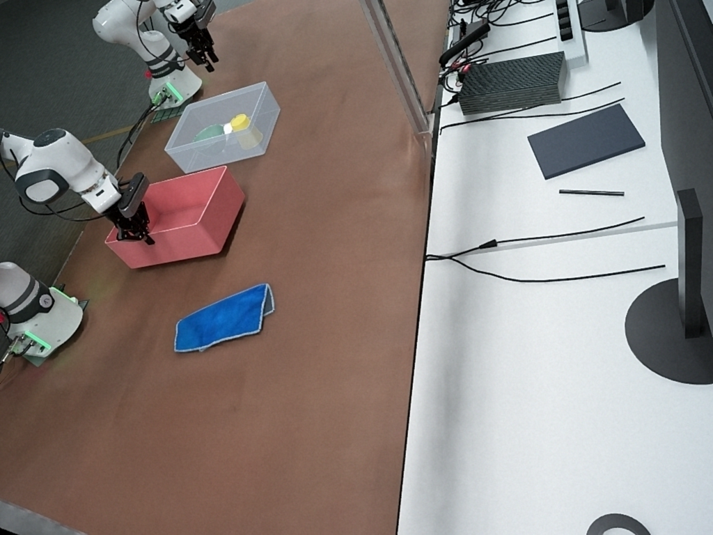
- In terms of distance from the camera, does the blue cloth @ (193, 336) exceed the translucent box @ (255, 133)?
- No
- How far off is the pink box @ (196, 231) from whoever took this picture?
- 147 centimeters
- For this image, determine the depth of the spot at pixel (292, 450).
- 111 centimeters
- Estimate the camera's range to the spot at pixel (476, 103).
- 149 centimeters
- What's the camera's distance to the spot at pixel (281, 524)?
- 102 centimeters
